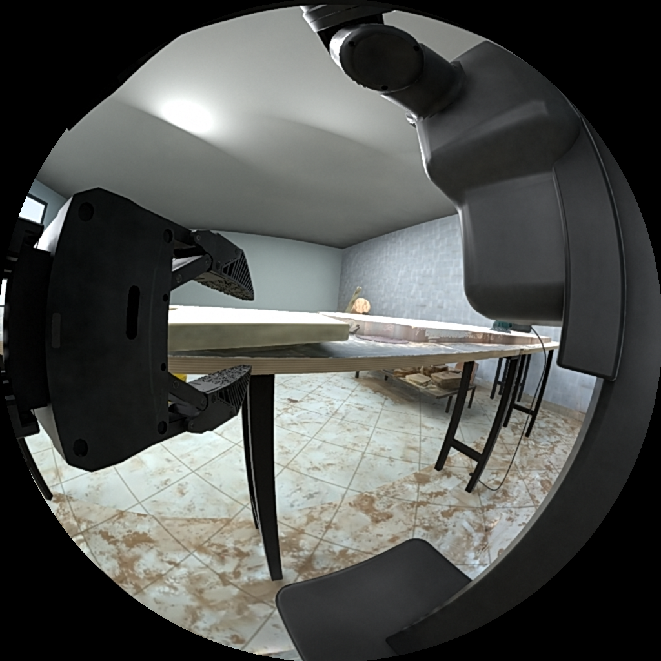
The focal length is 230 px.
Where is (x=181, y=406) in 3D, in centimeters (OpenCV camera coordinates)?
(-8.7, 4.4, 10.9)

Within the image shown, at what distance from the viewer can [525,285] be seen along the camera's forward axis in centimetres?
14.7

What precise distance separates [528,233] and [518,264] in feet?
0.104

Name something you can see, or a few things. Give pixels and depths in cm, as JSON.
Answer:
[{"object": "pale board", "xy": [261, 330], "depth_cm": 20.8}, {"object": "large wooden slab", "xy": [376, 330], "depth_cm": 54.2}]

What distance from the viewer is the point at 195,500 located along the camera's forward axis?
2.875 ft

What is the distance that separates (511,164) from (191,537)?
150.7 centimetres

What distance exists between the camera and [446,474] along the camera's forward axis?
130.1 cm

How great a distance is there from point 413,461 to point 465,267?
1750 millimetres

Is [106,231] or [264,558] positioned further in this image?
[264,558]

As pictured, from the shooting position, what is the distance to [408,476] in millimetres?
1321

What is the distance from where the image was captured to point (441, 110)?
156 millimetres

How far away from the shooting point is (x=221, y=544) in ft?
2.126

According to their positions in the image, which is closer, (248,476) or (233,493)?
(248,476)

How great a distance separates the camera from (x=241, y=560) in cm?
58.9

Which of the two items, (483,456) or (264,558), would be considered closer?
(264,558)

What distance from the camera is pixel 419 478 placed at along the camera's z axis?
129.1cm

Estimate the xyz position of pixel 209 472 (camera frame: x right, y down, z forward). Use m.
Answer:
(-0.784, 0.922, 1.139)

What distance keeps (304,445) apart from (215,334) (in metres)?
1.746
